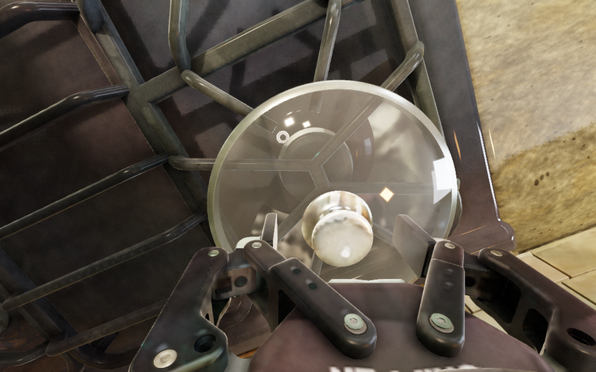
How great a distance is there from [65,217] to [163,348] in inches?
12.13

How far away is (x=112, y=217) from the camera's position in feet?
0.91

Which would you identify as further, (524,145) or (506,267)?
(524,145)

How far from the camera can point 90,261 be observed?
0.29 meters

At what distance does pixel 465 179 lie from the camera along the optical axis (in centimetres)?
26.0

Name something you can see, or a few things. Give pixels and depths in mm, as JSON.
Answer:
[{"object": "grate", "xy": [93, 359], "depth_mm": 278}]

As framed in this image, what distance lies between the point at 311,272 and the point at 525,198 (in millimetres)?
302

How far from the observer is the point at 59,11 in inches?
6.75

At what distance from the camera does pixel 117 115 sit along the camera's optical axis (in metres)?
0.25

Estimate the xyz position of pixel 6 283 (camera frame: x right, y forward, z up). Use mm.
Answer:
(-291, 245, -98)

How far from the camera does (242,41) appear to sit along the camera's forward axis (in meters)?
0.19

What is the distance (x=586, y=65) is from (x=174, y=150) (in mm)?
385

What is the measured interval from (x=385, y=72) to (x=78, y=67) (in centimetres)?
29.3

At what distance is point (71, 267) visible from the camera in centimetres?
29.4

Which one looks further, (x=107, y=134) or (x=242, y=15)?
(x=107, y=134)

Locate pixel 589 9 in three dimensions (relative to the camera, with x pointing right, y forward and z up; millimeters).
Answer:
(258, 218, 157)

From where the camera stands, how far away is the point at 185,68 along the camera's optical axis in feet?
0.61

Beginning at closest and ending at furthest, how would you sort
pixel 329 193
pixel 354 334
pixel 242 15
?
pixel 354 334 < pixel 329 193 < pixel 242 15
